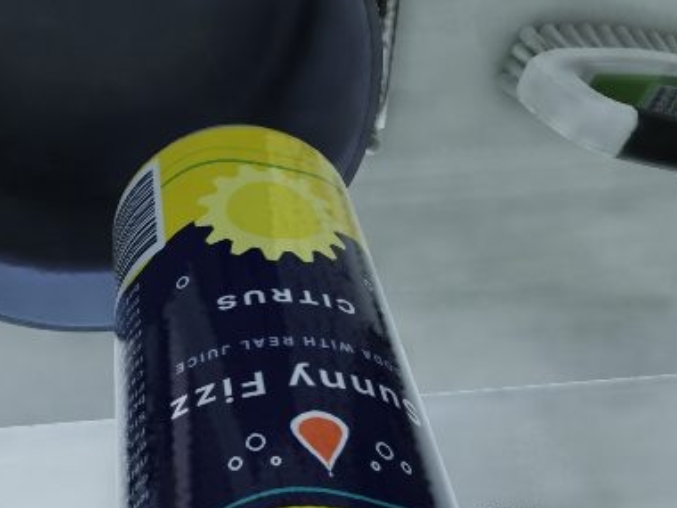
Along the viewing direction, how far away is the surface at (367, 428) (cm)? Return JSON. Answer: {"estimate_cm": 14.0}
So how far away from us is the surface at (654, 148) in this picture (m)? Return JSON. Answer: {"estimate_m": 0.371}
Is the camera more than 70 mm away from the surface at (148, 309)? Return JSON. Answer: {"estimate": true}
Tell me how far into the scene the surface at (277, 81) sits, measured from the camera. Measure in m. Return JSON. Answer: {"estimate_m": 0.341}
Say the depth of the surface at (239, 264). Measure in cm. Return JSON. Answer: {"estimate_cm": 16.5}
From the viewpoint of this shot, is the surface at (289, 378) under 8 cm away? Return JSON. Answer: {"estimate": false}
